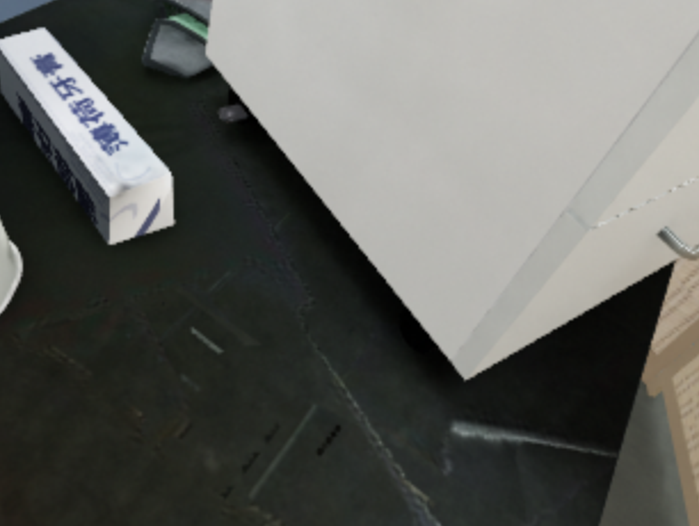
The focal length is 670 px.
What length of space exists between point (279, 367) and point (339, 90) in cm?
20.8

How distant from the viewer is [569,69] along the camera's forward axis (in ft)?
1.111

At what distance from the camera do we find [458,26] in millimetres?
384

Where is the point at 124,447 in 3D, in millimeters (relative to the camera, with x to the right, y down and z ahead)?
(-145, 118, 431)

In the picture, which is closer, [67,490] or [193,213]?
[67,490]

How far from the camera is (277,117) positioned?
1.862 feet

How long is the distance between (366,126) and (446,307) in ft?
0.455

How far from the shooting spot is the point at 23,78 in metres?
0.533

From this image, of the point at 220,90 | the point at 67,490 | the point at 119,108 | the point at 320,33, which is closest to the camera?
the point at 67,490

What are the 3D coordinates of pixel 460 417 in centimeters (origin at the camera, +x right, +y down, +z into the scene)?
(8.2, 11.5, 51.8)

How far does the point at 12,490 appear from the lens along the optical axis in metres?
0.396

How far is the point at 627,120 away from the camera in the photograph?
1.064 feet

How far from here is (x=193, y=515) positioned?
0.418m

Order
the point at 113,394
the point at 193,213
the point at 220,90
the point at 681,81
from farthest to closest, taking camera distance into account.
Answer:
the point at 220,90 > the point at 193,213 > the point at 113,394 > the point at 681,81

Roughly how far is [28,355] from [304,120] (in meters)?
0.269

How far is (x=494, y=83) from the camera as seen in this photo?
0.377m

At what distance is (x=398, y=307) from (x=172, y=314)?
0.609 feet

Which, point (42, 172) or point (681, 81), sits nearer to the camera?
point (681, 81)

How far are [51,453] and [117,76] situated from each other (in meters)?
0.386

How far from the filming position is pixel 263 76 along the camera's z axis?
22.21 inches

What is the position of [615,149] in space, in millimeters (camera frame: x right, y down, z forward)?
(129, -55, 334)

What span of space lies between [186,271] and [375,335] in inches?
6.27

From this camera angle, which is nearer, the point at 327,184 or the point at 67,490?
the point at 67,490
